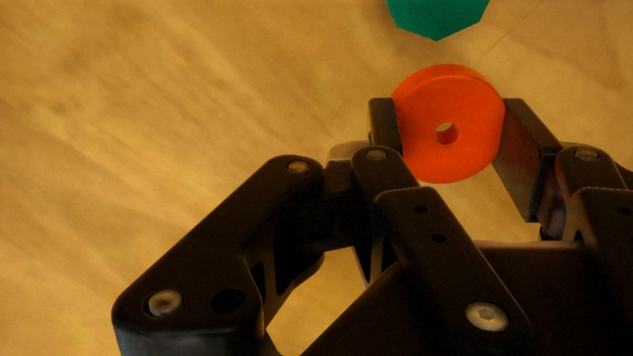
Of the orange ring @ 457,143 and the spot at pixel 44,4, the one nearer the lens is the orange ring @ 457,143.
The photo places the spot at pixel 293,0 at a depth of 21.8cm.
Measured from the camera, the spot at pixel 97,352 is 32.9cm away.
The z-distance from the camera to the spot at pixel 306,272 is 12.4cm.
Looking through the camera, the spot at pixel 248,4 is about 22.0cm away.
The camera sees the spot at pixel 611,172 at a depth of 11.5cm.
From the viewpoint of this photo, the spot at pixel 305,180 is 11.4cm away.
